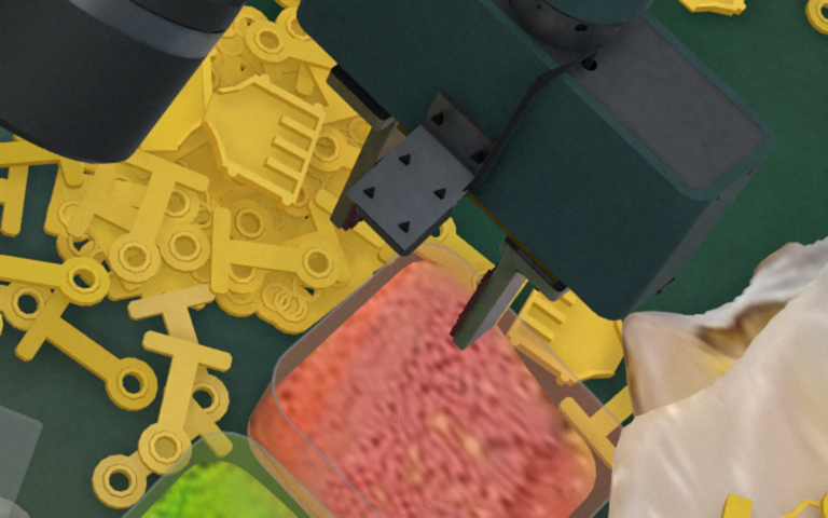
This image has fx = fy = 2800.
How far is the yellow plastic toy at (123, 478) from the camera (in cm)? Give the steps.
Physical span ≈ 2.2 cm
Edges: (96, 496), (144, 465)
Apparent span = √((144 − 96)² + (496 − 465)²) = 57 px
Distance = focal length × physical span / apparent span = 2800 × 2.2 / 57 = 108.1 cm
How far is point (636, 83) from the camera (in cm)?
86.1
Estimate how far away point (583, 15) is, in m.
0.838
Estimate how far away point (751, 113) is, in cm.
86.9
